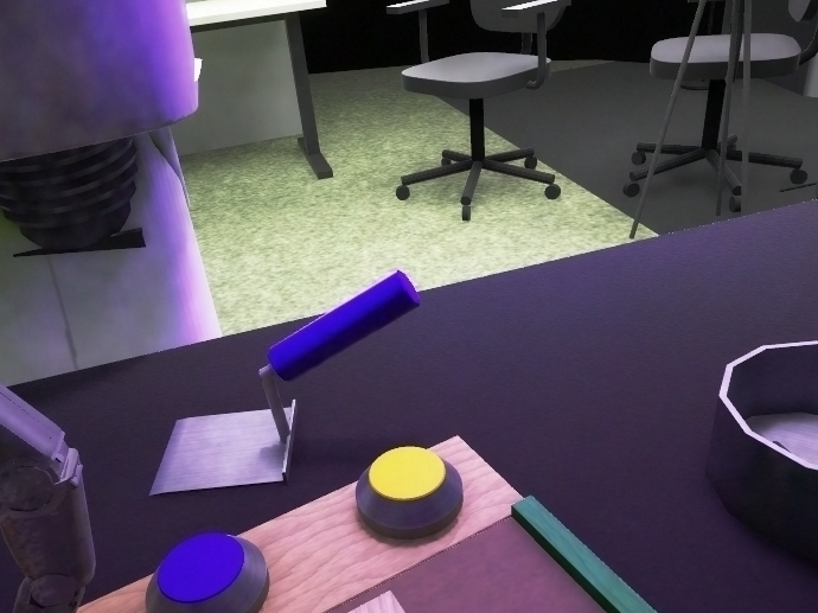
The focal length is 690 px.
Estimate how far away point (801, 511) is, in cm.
27.2
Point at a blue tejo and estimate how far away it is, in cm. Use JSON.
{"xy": [222, 604], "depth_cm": 23.6}
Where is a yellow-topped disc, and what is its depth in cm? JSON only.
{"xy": [413, 476], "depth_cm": 27.5}
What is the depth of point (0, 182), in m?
0.516
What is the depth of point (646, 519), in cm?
30.8
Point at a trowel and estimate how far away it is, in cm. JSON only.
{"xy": [210, 458], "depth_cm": 37.2}
